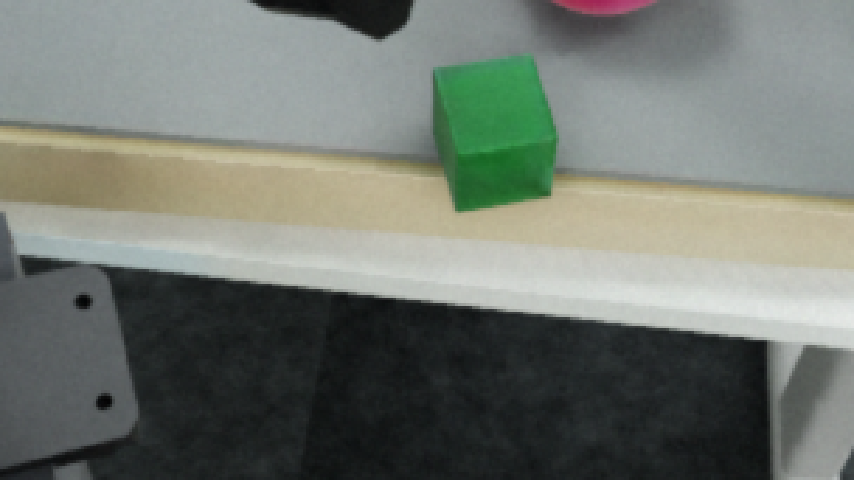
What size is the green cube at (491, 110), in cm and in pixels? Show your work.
Physical span ~ 5.5 cm
Edge pixels: (483, 60), (507, 204)
Apparent span = sqrt((507 - 483)**2 + (204 - 60)**2) = 146 px
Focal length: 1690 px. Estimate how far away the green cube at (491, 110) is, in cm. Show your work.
Depth = focal length * physical span / apparent span = 1690 * 5.5 / 146 = 63.7 cm
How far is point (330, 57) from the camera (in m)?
0.665
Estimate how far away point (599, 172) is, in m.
0.652
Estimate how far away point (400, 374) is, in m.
1.466
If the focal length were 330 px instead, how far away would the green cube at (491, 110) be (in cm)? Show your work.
Depth = focal length * physical span / apparent span = 330 * 5.5 / 146 = 12.4 cm
